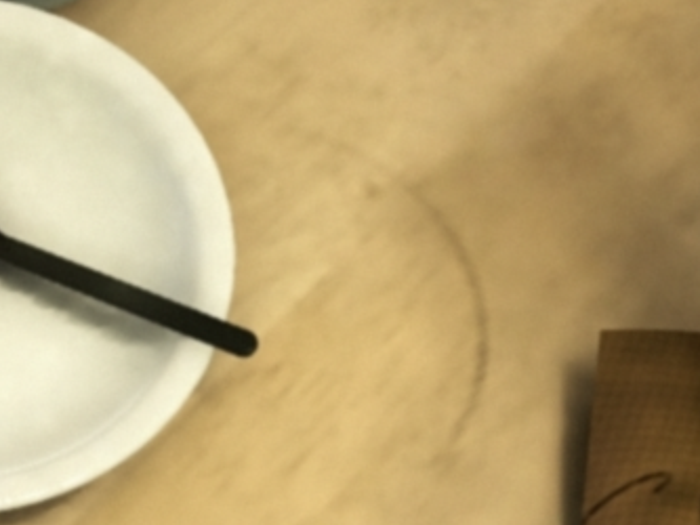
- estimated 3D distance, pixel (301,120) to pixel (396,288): 6 cm
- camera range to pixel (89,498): 48 cm
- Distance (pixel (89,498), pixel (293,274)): 9 cm
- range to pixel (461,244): 53 cm
